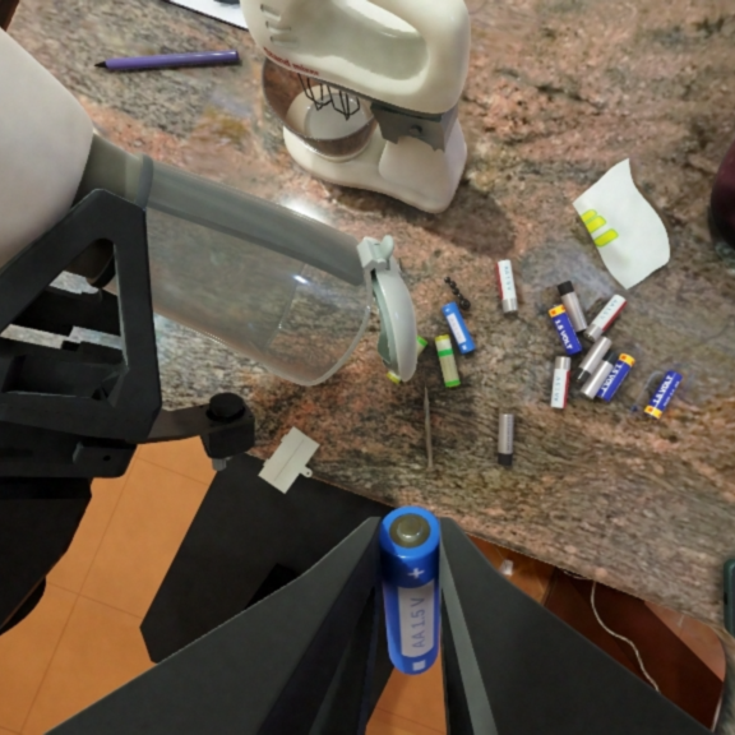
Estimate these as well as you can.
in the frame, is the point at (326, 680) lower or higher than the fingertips Lower
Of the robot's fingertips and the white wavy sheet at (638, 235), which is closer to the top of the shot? The white wavy sheet at (638, 235)
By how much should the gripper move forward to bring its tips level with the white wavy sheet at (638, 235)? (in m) 0.342 m
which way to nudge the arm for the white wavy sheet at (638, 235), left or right Right
